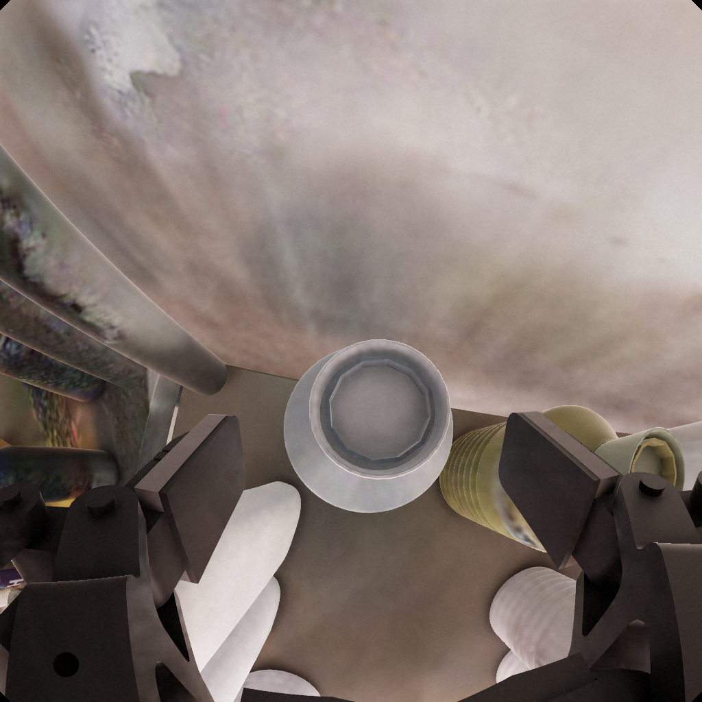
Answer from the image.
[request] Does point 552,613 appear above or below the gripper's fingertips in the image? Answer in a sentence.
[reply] Point 552,613 appears below the gripper's fingertips in the image.
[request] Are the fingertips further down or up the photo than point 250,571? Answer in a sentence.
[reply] In the photo, the fingertips appear further up.
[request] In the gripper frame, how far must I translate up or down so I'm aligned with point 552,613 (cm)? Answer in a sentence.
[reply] The gripper's vertical error to point 552,613, expressed in its own frame, is 18.3 cm down.
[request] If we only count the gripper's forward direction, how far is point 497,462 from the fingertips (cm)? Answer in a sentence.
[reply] Measured along the approach axis, the fingertips are short of point 497,462 by 7.7 cm.
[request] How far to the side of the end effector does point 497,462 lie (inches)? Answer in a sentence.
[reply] Compared with the fingertips, point 497,462 sits off to the side by 3.0 in right.
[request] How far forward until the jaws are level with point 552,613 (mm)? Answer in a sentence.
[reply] Measured along the approach axis, the fingertips are short of point 552,613 by 46 mm.
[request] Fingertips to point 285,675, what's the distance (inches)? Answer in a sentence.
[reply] The straight-line distance between the gripper tips and point 285,675 is 12.7 in.
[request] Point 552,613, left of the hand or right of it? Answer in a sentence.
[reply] Aligning the TCP with point 552,613 requires a shift to the right.
